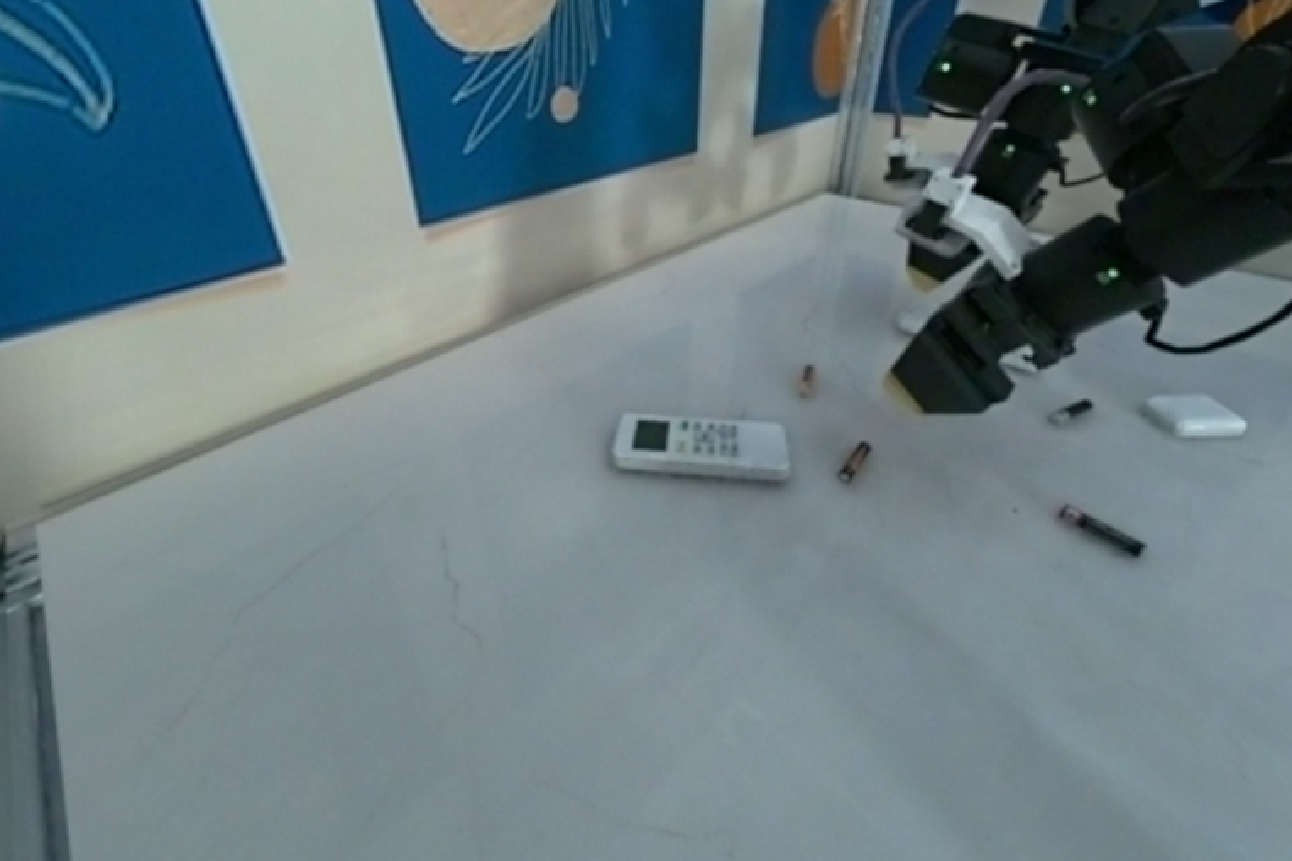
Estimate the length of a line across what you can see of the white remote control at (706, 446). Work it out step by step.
Physical size ≈ 13.0 cm
Opposite edges: (613, 440), (787, 452)
Size in the image = √((787 − 613)² + (452 − 440)²) = 174 px
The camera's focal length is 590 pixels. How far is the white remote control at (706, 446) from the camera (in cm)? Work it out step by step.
Depth = focal length × physical size / size in the image = 590 × 13.0 / 174 = 44.1 cm
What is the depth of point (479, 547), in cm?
39.4
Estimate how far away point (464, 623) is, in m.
0.346
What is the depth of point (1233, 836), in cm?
24.6
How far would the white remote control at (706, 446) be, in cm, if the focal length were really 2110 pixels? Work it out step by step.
Depth = focal length × physical size / size in the image = 2110 × 13.0 / 174 = 157.6 cm
